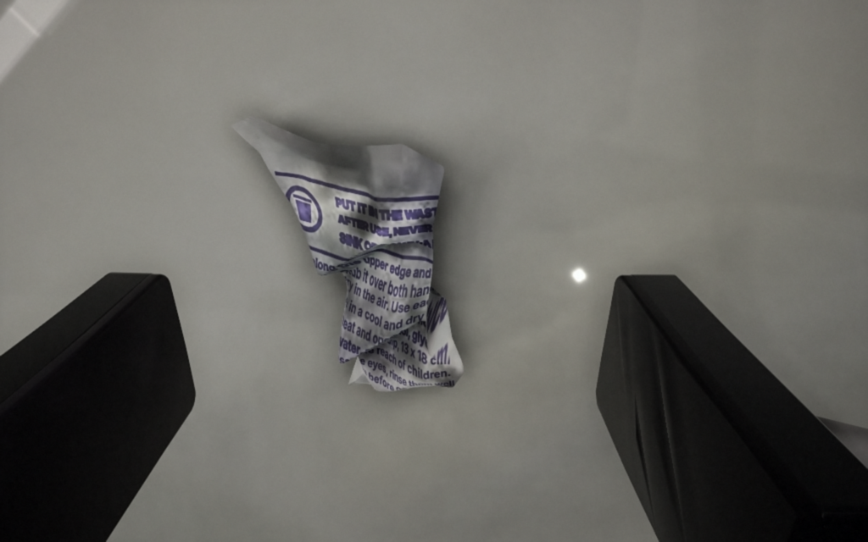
<question>How far does the point at [842, 67] sit to either side of the jaws?</question>
<answer>Right: 0.07 metres.</answer>
<question>In the direction the gripper is pointing, how far off is the point at [740, 179]?</question>
<answer>0.03 metres.</answer>
<question>Relative to the gripper's current aim, how far over and up or down is the point at [583, 494]?</question>
<answer>Right: 0.04 metres; down: 0.06 metres.</answer>
<question>Where does the point at [740, 179] sit laterally compared with the fingertips?</question>
<answer>Right: 0.06 metres.</answer>
<question>In gripper-forward terms, how far away is the point at [842, 67] from the tips?</question>
<answer>0.03 metres.</answer>
